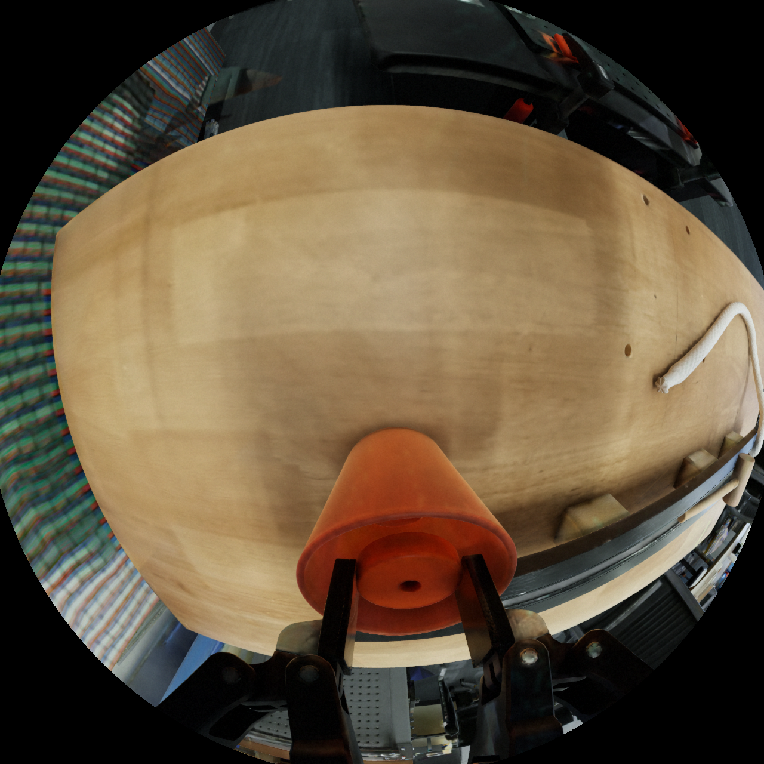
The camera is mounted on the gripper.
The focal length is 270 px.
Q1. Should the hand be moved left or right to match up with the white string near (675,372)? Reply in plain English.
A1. Right, I think.

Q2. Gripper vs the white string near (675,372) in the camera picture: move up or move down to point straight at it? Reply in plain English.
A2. Up, toward the white string near (675,372).

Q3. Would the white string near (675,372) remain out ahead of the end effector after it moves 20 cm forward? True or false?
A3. false

